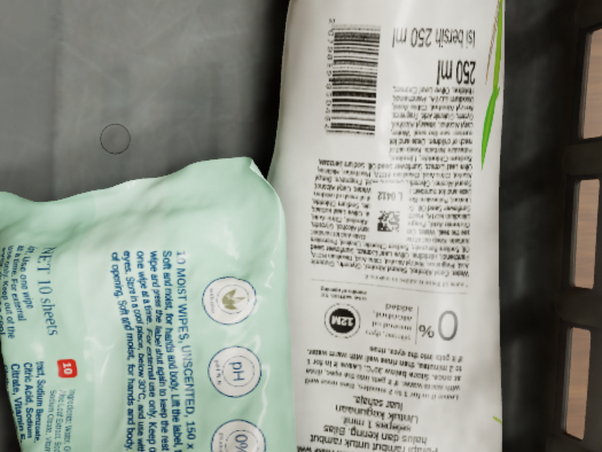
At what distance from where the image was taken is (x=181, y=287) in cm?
27.5

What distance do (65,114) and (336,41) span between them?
80 mm

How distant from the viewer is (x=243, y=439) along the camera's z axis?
0.274 meters

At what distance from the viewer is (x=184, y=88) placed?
1.012 ft

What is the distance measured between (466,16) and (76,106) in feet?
0.340

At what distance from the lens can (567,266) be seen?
0.982 feet

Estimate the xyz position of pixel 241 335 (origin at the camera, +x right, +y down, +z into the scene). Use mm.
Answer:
(-14, 26, 275)

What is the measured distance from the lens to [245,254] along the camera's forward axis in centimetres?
27.9

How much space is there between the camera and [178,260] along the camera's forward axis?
275 millimetres

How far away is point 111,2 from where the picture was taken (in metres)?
0.307

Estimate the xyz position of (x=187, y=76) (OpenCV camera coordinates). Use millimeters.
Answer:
(-30, -39, 309)

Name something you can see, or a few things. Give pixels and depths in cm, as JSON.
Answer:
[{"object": "green wet wipes packet", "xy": [192, 386], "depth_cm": 27.8}]

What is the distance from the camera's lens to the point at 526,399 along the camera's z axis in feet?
1.024

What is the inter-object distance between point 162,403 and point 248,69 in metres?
0.091

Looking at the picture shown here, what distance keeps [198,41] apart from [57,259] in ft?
0.233
